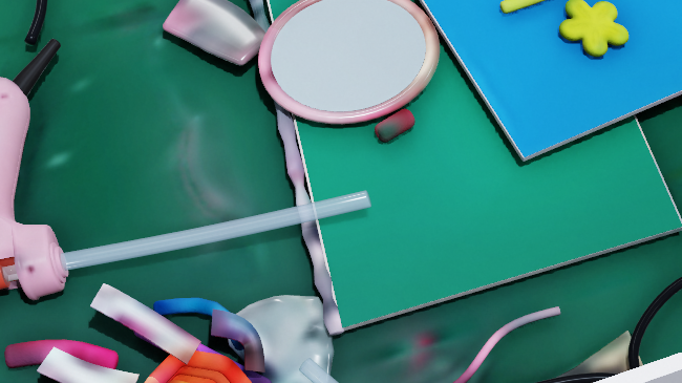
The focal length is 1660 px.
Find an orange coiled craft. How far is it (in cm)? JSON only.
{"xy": [219, 365], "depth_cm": 70.9}
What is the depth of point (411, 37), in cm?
79.7
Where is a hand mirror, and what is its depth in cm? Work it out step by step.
Position in the image: (319, 55)
Edge pixels: (211, 54), (439, 54)
Size in the image = 439 - 211 = 228 px
Actual size: about 11.0 cm
Depth = focal length * actual size / size in the image = 1660 * 11.0 / 228 = 80.1 cm
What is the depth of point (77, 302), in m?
0.75
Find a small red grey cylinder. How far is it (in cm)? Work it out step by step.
Position in the image: (389, 128)
Edge pixels: (376, 136), (413, 114)
Size in the image = sqrt((413 - 376)^2 + (136 - 114)^2) = 43 px
Actual size: about 2.0 cm
Depth = focal length * actual size / size in the image = 1660 * 2.0 / 43 = 77.2 cm
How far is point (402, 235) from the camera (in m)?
0.75
